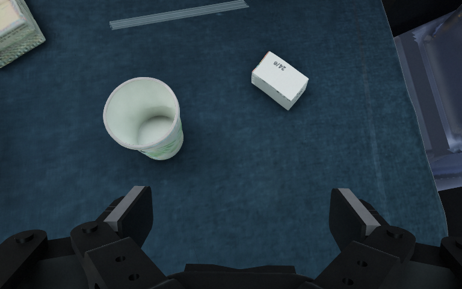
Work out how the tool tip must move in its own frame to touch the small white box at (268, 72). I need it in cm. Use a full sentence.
It's 3.2 centimeters to the right, 5.6 centimeters up and 23.2 centimeters forward.

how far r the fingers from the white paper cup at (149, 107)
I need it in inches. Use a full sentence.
The straight-line distance between the gripper tips and the white paper cup at (149, 107) is 9.0 inches.

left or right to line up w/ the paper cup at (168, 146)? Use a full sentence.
To grasp the paper cup at (168, 146), the jaws have to slide left.

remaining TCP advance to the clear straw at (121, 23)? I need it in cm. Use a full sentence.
Moving straight along its axis, the tool tip reaches the level of the clear straw at (121, 23) after 28.3 centimeters.

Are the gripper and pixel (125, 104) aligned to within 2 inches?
No

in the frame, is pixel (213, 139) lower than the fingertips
No.

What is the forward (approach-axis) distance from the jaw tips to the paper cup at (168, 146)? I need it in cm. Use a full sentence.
Looking down the gripper's axis, the fingertips are behind the paper cup at (168, 146) by 16.2 centimeters.

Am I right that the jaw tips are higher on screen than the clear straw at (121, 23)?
No.

